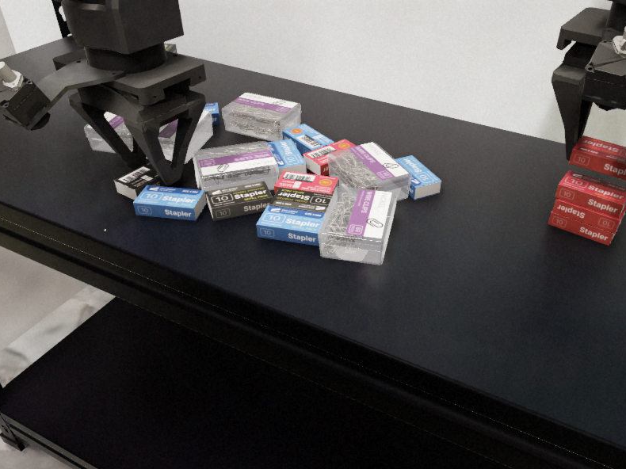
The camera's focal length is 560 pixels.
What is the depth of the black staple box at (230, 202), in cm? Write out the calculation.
Real size ≈ 5.2 cm
Edges: (208, 206), (271, 195)
Apparent size = √((271 - 208)² + (206 - 195)²) = 64 px
Depth = focal length · real size / apparent size = 560 · 5.2 / 64 = 45.5 cm
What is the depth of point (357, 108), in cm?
63.6
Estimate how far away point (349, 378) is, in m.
0.382
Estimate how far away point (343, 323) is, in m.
0.370
